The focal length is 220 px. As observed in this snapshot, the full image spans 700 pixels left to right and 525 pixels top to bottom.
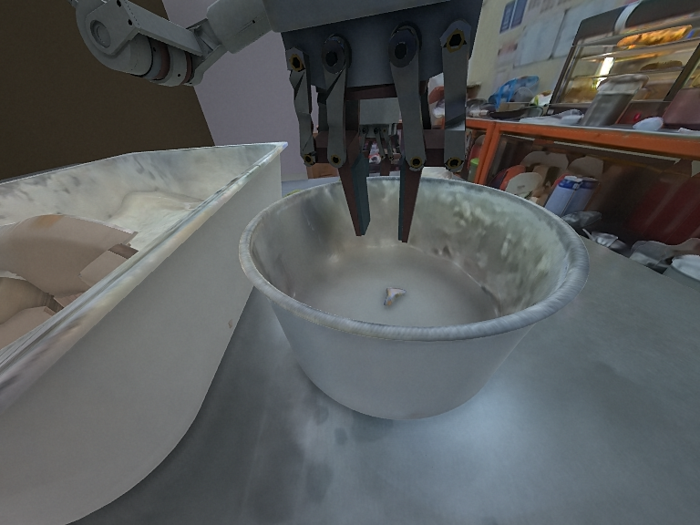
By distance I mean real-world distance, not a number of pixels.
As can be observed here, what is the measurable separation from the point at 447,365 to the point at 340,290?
193mm

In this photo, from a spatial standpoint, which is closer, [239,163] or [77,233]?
[77,233]

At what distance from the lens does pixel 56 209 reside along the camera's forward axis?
31.3 cm

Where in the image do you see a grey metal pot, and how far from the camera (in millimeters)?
(405, 369), 111 millimeters

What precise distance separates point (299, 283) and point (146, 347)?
0.513ft

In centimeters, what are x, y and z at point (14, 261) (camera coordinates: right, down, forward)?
(-27.7, -0.1, 18.1)

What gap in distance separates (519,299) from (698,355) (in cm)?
18.7

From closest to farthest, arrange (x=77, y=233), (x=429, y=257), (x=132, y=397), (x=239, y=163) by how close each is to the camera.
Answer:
1. (x=132, y=397)
2. (x=77, y=233)
3. (x=429, y=257)
4. (x=239, y=163)

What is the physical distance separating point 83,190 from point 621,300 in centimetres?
76.4

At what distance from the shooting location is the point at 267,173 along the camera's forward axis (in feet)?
1.11

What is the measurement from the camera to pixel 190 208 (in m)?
0.44

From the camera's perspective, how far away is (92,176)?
0.36 meters

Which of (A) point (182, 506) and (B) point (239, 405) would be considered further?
(B) point (239, 405)

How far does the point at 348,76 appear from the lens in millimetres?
99

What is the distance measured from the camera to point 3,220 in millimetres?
264

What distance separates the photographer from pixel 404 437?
16.2 cm

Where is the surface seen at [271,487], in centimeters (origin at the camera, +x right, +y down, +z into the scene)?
(-5.2, 14.8, 14.4)

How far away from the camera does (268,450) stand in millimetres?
160
